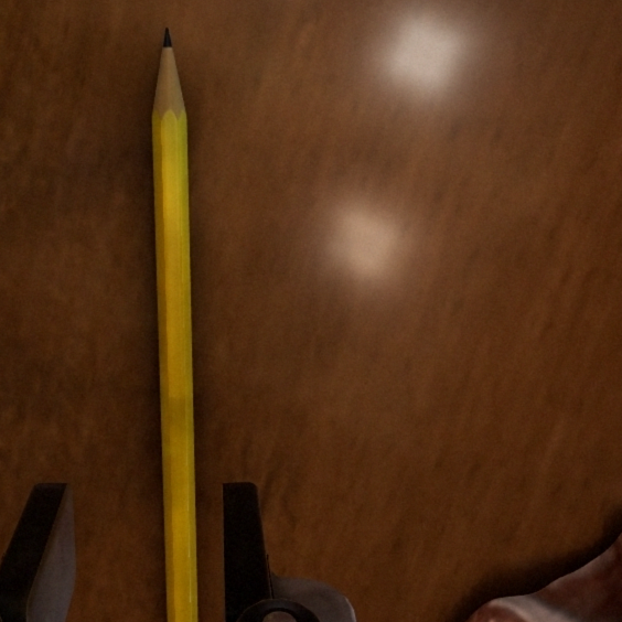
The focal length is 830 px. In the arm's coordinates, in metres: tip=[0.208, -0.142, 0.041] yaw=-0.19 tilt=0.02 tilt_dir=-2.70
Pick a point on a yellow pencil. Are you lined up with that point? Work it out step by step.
Yellow pencil: at (172, 151)
Going straight down, the gripper lands at: (163, 424)
Error right in the image ~ 0.002 m
Error up in the image ~ 0.067 m
Image right, in the arm's axes = (cos(yaw), sin(yaw)) = (cos(-0.19), sin(-0.19)) = (0.982, -0.189)
Image up, in the arm's axes = (-sin(yaw), cos(yaw)) = (0.189, 0.982)
Move = error right * image right + error up * image up = 0.002 * (0.982, -0.189) + 0.067 * (0.189, 0.982) = (0.015, 0.065) m
New position = tip + move = (0.208, -0.142) + (0.015, 0.065) = (0.223, -0.077) m
Length of the move = sqrt(0.015**2 + 0.065**2) = 0.067 m
Lined up (within 0.02 m)? 0.067 >= 0.02, so no
